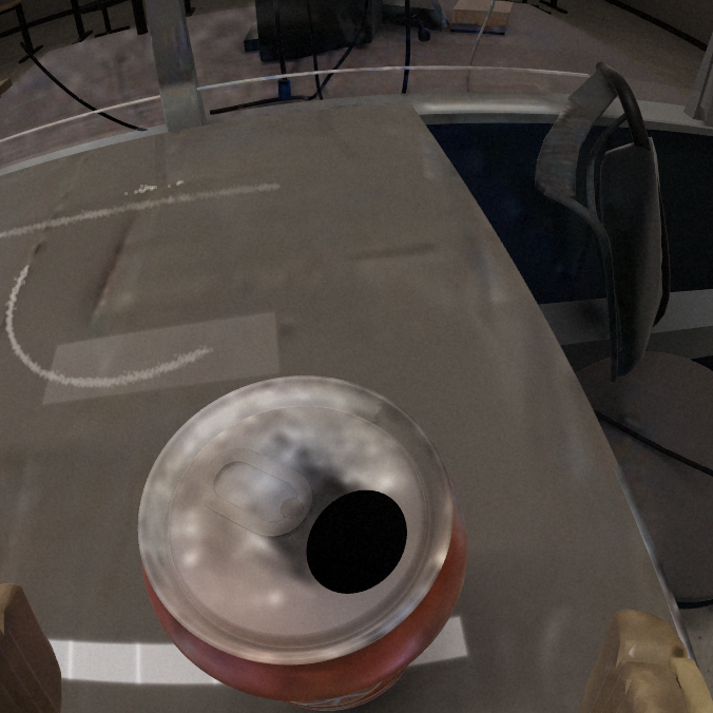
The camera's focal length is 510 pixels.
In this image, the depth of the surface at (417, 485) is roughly 0.09 m.
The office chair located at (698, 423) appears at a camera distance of 0.73 m.
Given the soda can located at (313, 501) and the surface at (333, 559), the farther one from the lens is the surface at (333, 559).
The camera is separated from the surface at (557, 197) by 0.41 m.
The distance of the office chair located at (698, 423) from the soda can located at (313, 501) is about 0.87 m.
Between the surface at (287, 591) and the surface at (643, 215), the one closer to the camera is the surface at (287, 591).
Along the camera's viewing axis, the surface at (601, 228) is 0.41 m out.
